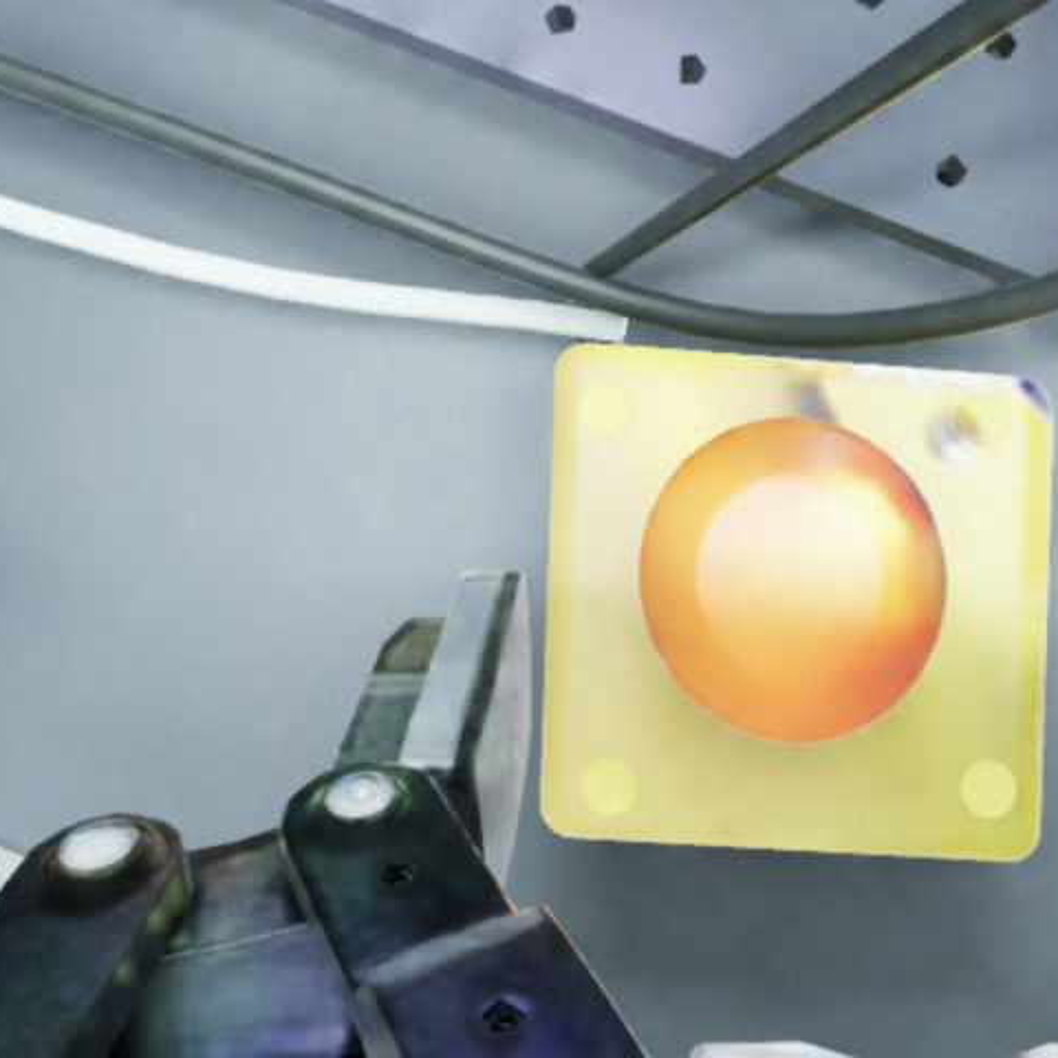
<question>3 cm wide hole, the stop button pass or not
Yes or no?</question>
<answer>no</answer>
